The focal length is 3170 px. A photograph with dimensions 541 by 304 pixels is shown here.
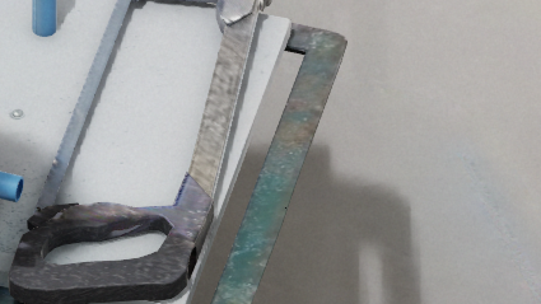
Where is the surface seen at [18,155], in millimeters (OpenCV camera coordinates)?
(-211, 3, 2649)

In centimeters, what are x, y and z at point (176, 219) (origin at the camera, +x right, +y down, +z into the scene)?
(-7.6, 5.5, 256.5)

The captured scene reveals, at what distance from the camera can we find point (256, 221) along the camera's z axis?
2.63 m

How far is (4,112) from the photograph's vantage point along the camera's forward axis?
2.69 meters

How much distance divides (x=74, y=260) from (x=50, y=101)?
199mm

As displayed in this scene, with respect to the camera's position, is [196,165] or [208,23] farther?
[208,23]

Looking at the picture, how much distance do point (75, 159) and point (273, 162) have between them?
0.556 ft

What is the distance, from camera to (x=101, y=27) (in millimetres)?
2782

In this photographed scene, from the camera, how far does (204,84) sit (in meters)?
2.73

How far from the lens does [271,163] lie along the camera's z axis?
8.811ft

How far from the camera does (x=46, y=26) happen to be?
2759mm

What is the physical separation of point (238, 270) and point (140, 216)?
0.09m

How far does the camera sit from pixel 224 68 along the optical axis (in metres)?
2.71

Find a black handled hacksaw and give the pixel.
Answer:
(199, 181)

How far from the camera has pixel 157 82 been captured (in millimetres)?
2730

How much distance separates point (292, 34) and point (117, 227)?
33.2 cm
